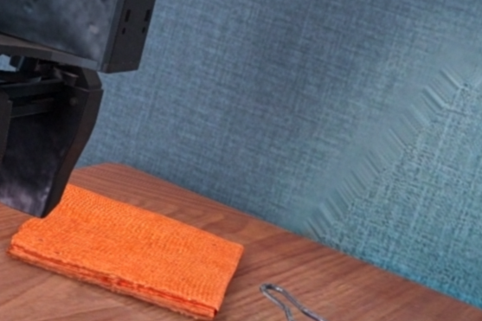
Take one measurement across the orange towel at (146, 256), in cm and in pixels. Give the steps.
Physical size ≈ 10.3 cm
Edge pixels: (32, 218), (228, 284)
Size in the image = √((228 - 32)² + (284 - 218)²) = 207 px
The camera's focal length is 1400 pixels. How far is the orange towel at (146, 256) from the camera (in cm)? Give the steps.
Distance = focal length × physical size / size in the image = 1400 × 10.3 / 207 = 69.7 cm
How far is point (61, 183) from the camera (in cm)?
50.1
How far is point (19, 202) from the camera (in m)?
0.499
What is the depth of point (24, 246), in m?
0.656
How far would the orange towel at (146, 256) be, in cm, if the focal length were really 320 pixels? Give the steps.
Distance = focal length × physical size / size in the image = 320 × 10.3 / 207 = 15.9 cm
